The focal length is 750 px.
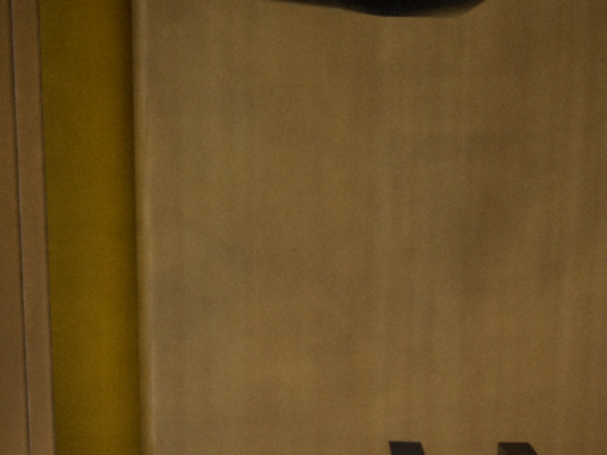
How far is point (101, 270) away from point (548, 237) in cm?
12.7

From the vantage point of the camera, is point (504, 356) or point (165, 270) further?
point (504, 356)

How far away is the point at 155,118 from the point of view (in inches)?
6.79

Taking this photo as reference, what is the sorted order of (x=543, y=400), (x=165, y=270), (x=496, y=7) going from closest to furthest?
1. (x=165, y=270)
2. (x=496, y=7)
3. (x=543, y=400)

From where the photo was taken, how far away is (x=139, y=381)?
0.198 m

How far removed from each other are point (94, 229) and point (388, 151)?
0.256 feet

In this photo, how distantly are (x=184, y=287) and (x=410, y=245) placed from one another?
62 millimetres

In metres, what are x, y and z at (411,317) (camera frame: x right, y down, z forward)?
(0.030, 0.025, 0.205)

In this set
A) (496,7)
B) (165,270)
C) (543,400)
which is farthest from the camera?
(543,400)

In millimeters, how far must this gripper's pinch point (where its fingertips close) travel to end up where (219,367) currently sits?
63

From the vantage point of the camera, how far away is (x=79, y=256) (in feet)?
0.618

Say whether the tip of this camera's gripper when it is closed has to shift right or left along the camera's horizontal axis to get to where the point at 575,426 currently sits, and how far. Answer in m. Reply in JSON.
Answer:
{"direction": "right", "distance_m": 0.052}

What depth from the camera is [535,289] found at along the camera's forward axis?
0.221 meters

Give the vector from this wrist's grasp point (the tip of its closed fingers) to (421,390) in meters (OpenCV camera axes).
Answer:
(0.000, -0.010, 0.048)

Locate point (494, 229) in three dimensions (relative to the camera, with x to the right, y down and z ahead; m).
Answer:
(0.055, 0.000, 0.212)

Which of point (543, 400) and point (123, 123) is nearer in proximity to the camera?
point (123, 123)

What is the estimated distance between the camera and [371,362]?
0.202 metres

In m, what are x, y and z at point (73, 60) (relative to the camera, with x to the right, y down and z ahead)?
(-0.056, -0.040, 0.182)

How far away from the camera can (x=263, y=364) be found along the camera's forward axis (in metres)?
0.190

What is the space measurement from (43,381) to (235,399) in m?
0.046

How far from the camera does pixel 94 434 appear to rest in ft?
0.640

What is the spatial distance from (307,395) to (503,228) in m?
0.073

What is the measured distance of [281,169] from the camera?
0.186m

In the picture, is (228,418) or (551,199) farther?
(551,199)

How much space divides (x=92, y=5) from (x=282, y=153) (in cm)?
5.8

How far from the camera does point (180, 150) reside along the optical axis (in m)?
0.175
